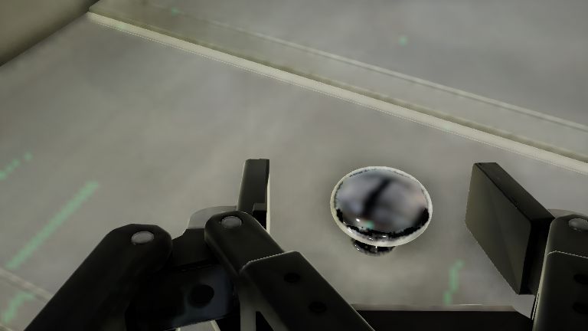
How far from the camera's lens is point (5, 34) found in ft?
0.827

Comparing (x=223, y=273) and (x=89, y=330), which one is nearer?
(x=89, y=330)

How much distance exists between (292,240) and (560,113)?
0.129 m

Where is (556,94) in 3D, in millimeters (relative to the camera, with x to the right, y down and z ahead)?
(113, -30, 234)

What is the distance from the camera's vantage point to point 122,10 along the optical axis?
0.283 meters

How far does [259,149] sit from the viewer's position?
0.208 metres

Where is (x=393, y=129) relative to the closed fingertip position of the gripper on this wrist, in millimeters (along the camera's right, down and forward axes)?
(17, -21, 47)

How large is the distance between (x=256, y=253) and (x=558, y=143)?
0.528 ft

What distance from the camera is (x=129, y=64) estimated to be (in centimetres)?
24.5

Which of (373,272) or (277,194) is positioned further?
(277,194)

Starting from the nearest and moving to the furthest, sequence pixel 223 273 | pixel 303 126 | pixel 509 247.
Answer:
pixel 223 273, pixel 509 247, pixel 303 126

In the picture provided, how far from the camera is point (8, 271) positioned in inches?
6.54

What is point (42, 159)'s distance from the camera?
0.659 ft

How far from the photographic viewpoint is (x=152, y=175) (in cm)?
19.7

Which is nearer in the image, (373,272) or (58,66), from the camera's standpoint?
(373,272)

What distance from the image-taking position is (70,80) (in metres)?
0.236

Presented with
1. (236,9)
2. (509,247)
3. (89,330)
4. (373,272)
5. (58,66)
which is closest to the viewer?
(89,330)

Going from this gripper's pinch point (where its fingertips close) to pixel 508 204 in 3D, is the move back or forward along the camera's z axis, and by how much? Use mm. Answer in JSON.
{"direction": "back", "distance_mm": 33}

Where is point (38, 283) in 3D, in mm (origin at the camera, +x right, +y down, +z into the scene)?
(-77, 36, 163)

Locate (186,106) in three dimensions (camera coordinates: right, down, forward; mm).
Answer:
(-45, -25, 225)

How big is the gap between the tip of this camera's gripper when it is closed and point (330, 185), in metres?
0.026

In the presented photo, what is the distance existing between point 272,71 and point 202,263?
5.86 inches

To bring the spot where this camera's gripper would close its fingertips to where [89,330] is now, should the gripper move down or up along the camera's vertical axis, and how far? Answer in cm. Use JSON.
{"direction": "down", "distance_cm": 2.0}

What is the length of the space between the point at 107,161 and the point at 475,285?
0.442 feet

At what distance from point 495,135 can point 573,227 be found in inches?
4.44

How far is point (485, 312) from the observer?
9.7 centimetres
